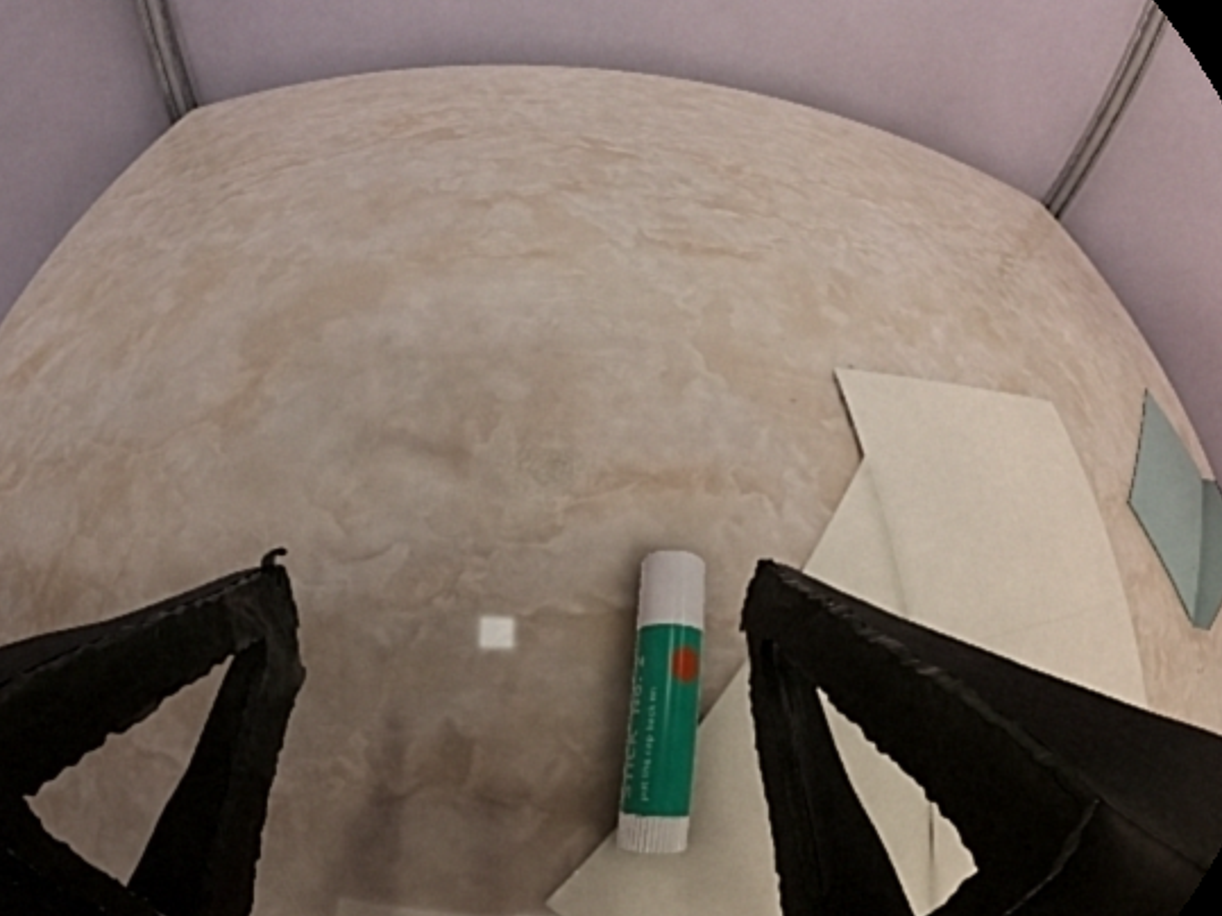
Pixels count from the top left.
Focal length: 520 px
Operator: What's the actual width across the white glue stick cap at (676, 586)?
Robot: 18 millimetres.
